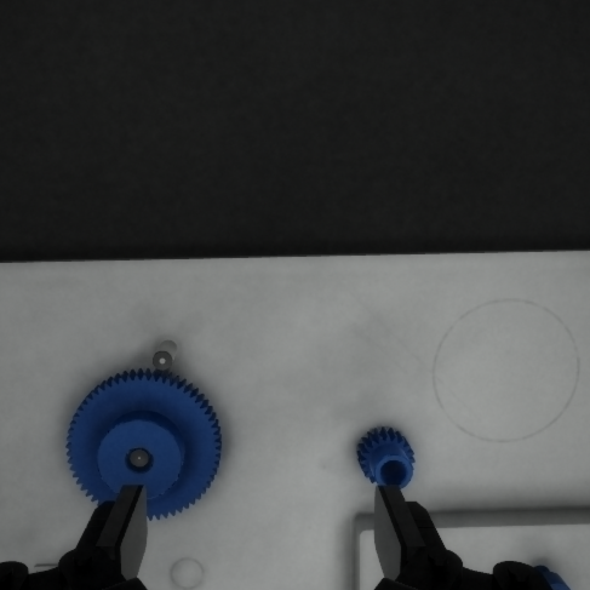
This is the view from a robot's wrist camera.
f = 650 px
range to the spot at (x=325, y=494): 28 cm
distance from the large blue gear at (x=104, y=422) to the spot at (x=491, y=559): 17 cm
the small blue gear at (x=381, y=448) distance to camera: 27 cm
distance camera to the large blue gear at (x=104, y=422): 26 cm
